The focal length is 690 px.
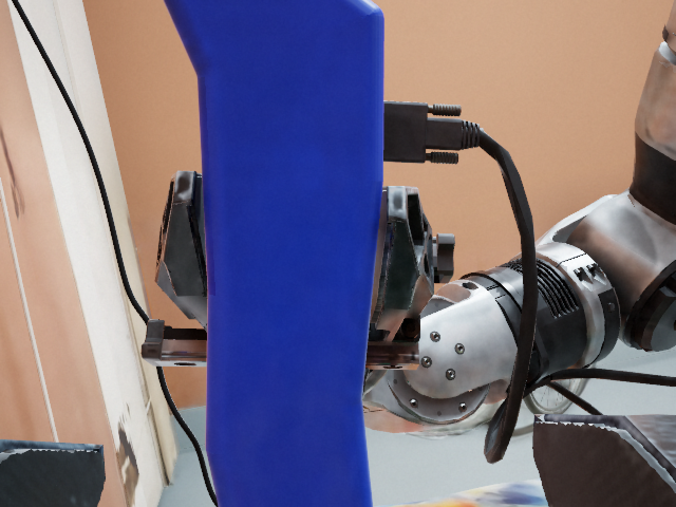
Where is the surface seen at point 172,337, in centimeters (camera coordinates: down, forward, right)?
(2.4, 20.1, -4.8)

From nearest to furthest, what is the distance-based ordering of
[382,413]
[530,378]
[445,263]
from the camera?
[445,263]
[382,413]
[530,378]

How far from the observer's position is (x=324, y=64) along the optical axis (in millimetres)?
126

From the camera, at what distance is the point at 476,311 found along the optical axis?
30.8 cm

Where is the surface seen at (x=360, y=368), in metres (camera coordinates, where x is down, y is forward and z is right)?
(0.022, 0.134, 0.004)

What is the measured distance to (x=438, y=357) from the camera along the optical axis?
29.3 cm

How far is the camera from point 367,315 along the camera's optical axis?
133 millimetres

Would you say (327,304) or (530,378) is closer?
(327,304)

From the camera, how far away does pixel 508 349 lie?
12.08 inches

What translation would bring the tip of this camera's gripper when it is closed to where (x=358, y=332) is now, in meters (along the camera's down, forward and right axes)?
(-0.014, 0.031, 0.007)

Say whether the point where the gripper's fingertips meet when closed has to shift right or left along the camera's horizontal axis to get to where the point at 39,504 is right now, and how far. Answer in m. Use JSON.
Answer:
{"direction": "left", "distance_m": 0.030}

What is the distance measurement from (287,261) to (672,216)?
269mm

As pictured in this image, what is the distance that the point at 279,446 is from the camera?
5.29 inches

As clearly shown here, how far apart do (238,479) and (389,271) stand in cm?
5.1

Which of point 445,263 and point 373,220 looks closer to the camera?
point 373,220

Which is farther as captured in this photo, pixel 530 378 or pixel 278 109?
pixel 530 378

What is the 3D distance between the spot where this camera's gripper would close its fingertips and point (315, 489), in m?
0.038

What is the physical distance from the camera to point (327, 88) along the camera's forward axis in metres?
0.126

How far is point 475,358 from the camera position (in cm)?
30.0

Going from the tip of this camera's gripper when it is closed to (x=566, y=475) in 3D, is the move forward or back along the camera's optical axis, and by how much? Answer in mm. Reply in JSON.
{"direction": "back", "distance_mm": 18}

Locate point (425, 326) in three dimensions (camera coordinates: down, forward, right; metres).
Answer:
(0.032, 0.298, 0.037)

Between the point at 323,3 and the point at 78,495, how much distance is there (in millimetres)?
89

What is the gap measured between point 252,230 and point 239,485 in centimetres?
5.0

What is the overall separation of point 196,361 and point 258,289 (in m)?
0.077

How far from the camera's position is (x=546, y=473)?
91 millimetres

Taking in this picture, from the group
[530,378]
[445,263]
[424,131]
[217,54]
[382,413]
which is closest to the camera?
[217,54]

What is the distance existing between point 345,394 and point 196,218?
4.5cm
